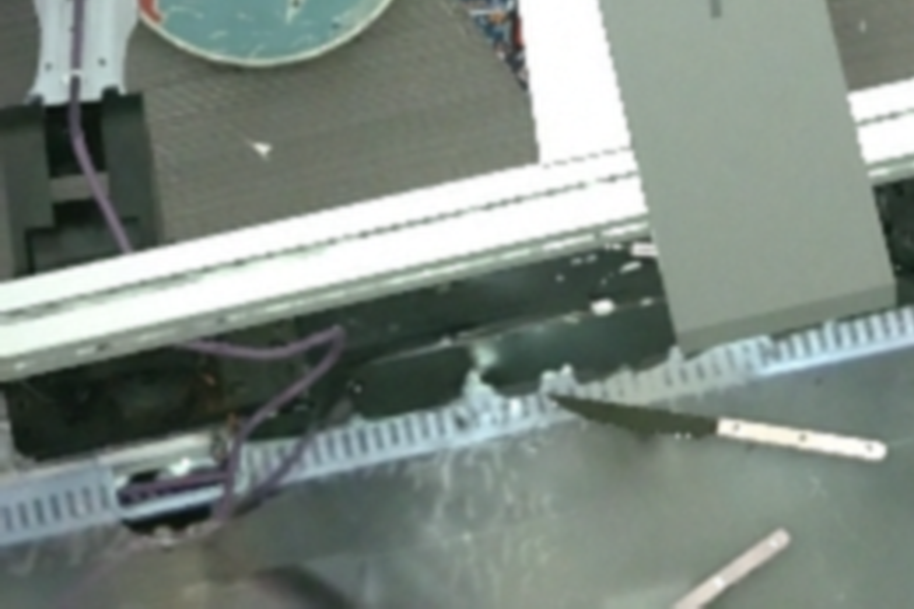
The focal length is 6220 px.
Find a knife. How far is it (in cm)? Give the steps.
Position in the image: (803, 442)
Opposite edges: (560, 406), (885, 454)
Apparent span = sqrt((885 - 560)^2 + (454 - 406)^2) = 329 px
Physical span: about 22.3 cm
Depth = focal length * physical span / apparent span = 6220 * 22.3 / 329 = 421.6 cm
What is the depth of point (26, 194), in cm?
381.1
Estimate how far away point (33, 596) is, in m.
4.16
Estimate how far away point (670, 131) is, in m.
2.33
